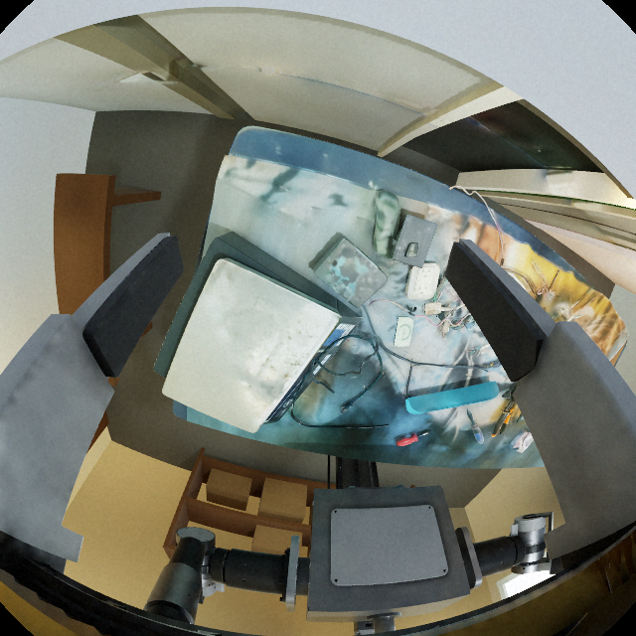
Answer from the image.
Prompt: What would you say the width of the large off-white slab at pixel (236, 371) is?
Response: 275 millimeters

